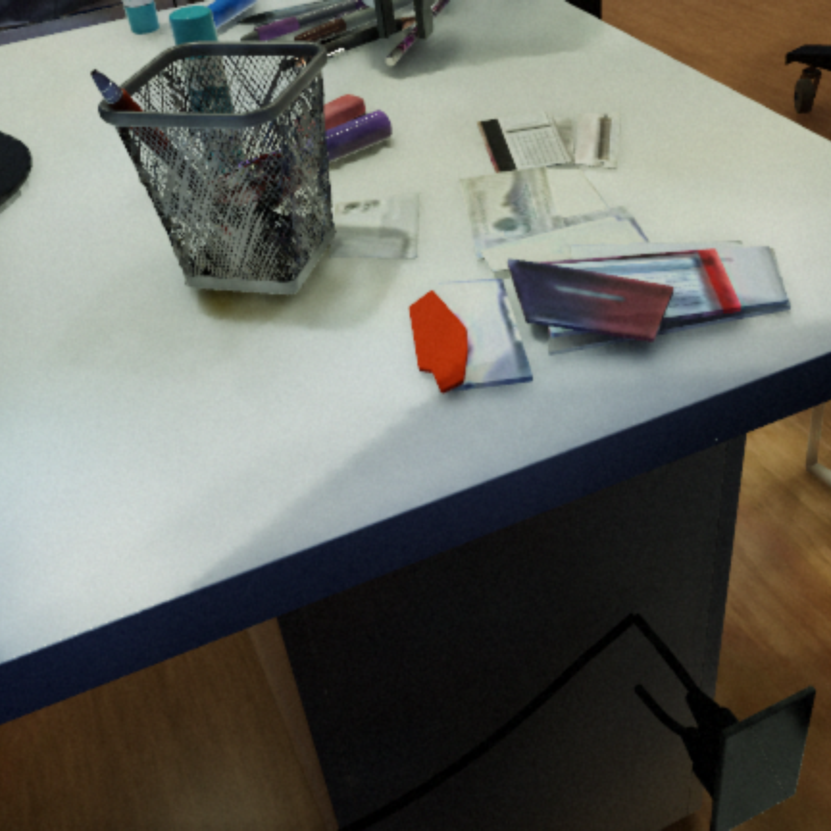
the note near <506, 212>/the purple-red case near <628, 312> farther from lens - the note
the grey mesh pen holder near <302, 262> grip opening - 0.103 meters
